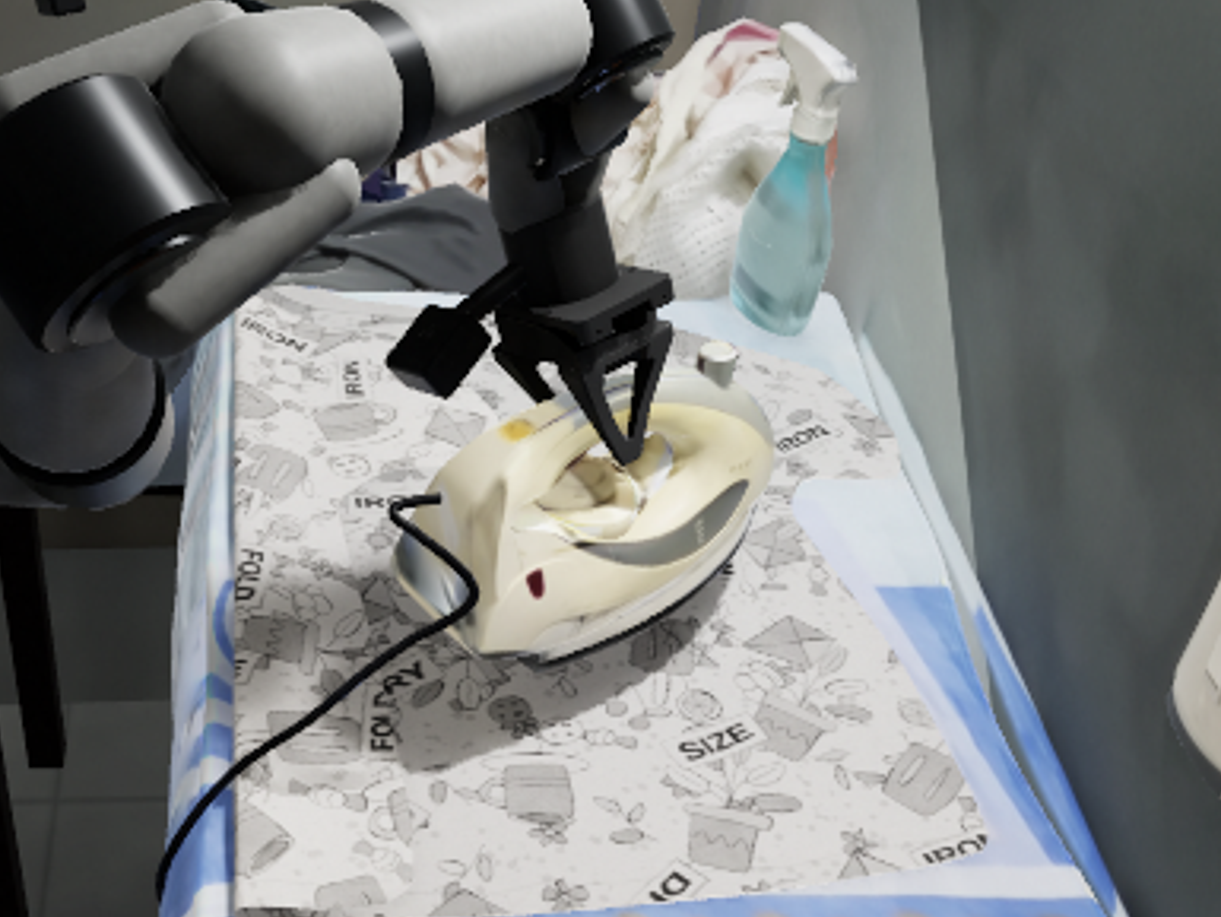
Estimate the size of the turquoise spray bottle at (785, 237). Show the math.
True span ≈ 14.8 cm
Opposite edges: (768, 332), (802, 143)
Span in the image = √((802 - 768)² + (332 - 143)²) = 192 px
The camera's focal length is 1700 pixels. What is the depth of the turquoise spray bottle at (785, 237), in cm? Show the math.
Depth = focal length · true span / span in the image = 1700 · 14.8 / 192 = 131.0 cm
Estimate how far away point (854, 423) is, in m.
1.261
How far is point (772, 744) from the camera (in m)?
1.001
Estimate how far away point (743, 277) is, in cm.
134.6
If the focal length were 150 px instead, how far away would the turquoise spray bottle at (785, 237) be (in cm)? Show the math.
Depth = focal length · true span / span in the image = 150 · 14.8 / 192 = 11.6 cm
